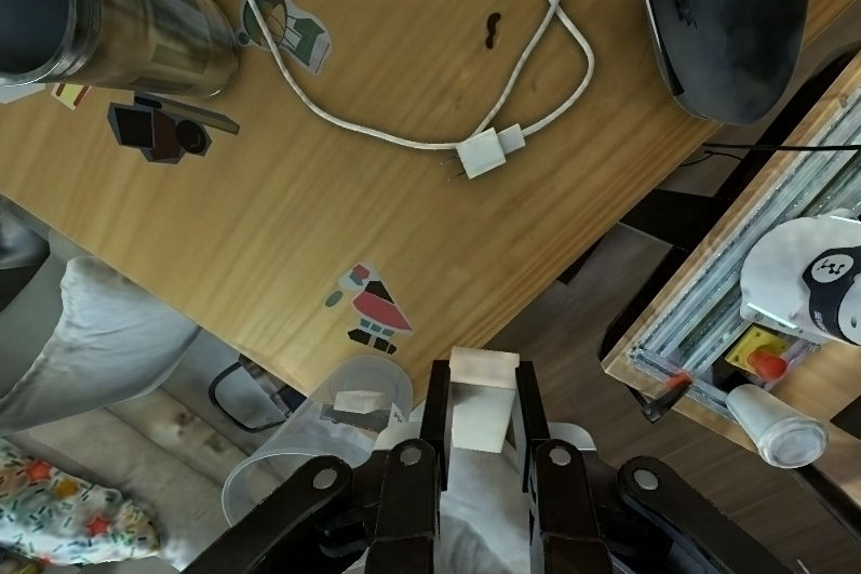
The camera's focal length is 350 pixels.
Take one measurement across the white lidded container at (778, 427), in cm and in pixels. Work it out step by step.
Actual span ≈ 8.9 cm
Opposite edges: (759, 453), (787, 404)
Span in the image = √((787 - 759)² + (453 - 404)²) = 56 px
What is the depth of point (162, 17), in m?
0.182
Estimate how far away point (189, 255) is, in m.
0.305
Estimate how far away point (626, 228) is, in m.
1.212
